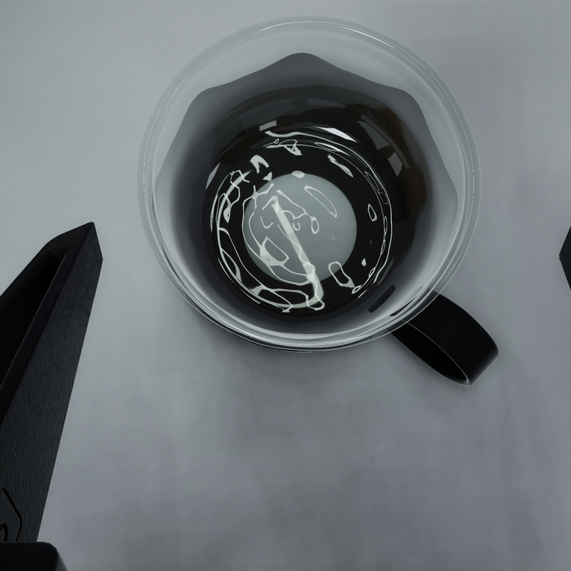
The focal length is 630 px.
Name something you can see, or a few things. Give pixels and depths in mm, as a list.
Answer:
- glass container (301,201): 183 mm

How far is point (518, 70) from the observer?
0.641 ft

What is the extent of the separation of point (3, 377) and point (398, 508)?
4.72 inches

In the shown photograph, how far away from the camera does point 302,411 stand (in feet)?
0.596

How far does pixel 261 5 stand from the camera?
19.6 cm

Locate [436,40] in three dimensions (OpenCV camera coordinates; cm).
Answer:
(4.7, -7.6, 19.6)

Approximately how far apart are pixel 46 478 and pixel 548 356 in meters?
0.144

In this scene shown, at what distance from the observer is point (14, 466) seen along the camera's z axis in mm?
86

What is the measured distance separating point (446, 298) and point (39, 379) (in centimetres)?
9.0

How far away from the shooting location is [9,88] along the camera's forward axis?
0.192 meters

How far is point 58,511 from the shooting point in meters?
0.177

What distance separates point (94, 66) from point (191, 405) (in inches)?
4.23

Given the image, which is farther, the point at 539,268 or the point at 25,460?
the point at 539,268

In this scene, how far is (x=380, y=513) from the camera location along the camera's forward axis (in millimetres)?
179

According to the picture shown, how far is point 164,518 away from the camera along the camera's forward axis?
17.7 centimetres

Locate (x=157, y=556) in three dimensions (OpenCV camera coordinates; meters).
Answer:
(-0.036, 0.076, 0.176)

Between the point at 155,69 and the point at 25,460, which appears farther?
the point at 155,69
